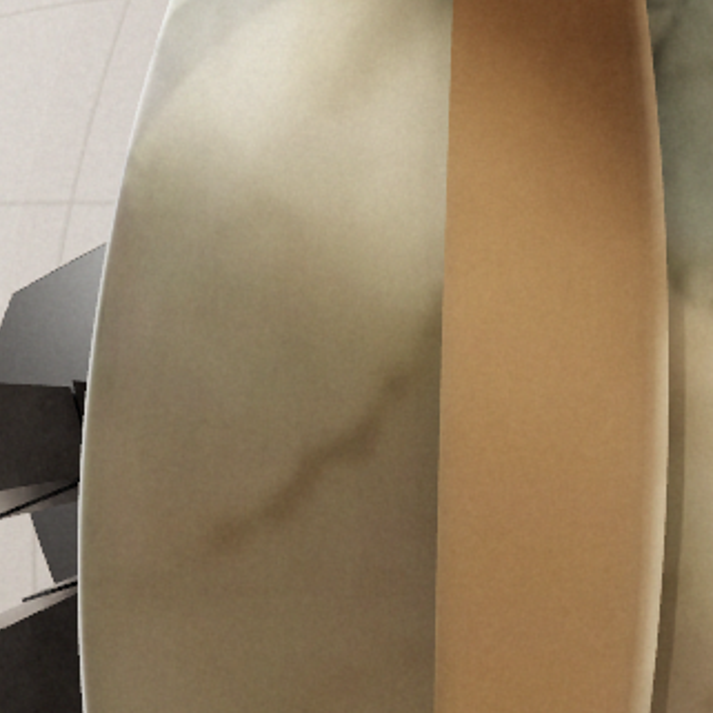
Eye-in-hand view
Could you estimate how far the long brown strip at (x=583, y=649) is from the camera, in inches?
The camera sees the long brown strip at (x=583, y=649) at a depth of 2.5 inches.
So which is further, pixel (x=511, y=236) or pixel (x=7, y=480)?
Comparing how far pixel (x=511, y=236) and pixel (x=7, y=480) are from the camera, the farther is pixel (x=7, y=480).
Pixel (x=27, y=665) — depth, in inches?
From where the picture was taken, pixel (x=27, y=665) is about 7.9 inches away.
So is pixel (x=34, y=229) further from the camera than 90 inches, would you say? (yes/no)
No
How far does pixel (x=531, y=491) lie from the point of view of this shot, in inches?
Pixel (x=531, y=491) has a depth from the camera of 2.6 inches.
